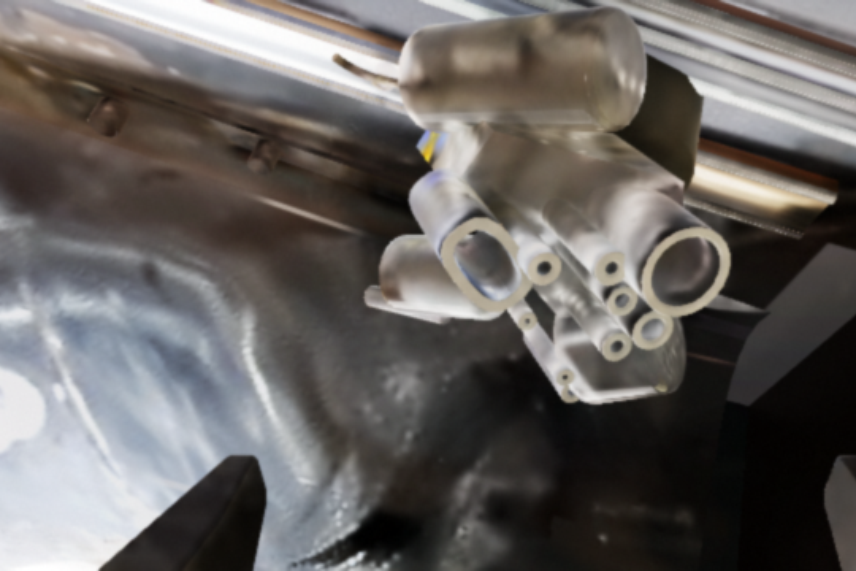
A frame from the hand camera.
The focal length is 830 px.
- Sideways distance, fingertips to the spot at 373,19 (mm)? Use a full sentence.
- The horizontal offset in the image from the tool tip to the spot at 373,19 is 37 mm to the left.
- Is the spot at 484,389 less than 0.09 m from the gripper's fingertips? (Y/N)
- N
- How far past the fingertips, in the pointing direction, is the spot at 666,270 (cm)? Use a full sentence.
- To be level with the spot at 666,270, the gripper must still advance 3 cm.
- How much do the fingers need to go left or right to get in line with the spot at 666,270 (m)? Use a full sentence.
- The off-center distance of the spot at 666,270 from the gripper centerline is 0.02 m to the right.
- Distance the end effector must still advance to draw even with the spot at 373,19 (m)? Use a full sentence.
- The approach-axis offset between the TCP and the spot at 373,19 is 0.11 m.
